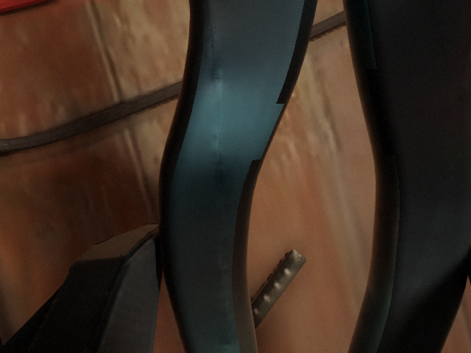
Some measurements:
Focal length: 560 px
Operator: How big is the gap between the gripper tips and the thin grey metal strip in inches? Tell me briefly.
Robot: 2.8 inches in a straight line.
